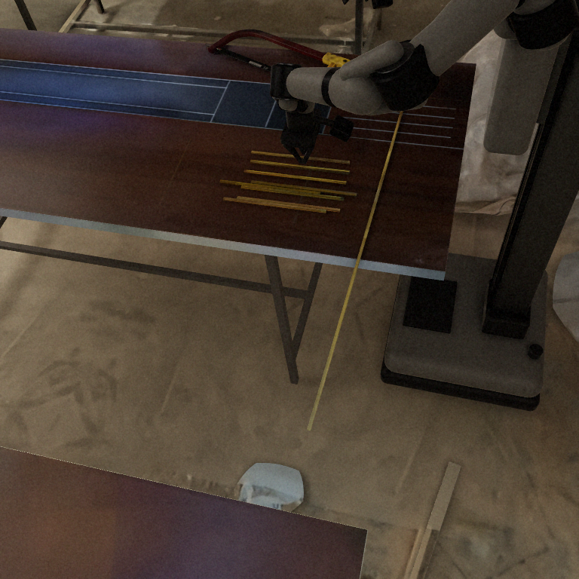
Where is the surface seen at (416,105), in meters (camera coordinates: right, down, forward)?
(0.188, -0.272, 0.919)

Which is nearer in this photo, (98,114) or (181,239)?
(181,239)

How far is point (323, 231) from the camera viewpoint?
136.0 centimetres

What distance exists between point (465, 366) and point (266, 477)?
2.285ft

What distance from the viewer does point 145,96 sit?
1680mm

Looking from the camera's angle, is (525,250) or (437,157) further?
(525,250)

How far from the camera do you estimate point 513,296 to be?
1.782m

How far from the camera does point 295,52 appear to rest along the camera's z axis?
172.7 centimetres

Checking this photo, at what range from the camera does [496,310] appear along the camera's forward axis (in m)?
1.861

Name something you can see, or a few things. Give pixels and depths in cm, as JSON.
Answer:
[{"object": "long yellow strip", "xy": [337, 329], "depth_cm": 121.2}]

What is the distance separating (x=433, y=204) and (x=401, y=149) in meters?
0.186

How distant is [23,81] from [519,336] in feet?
5.359

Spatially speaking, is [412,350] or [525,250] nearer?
[525,250]

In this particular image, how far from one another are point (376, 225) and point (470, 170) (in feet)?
4.109

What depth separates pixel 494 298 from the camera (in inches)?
72.03

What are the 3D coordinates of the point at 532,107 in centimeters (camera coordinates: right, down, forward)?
(47.6, -35.6, 121.6)

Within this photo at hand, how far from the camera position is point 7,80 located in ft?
5.832

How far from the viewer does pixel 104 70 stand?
1762 millimetres
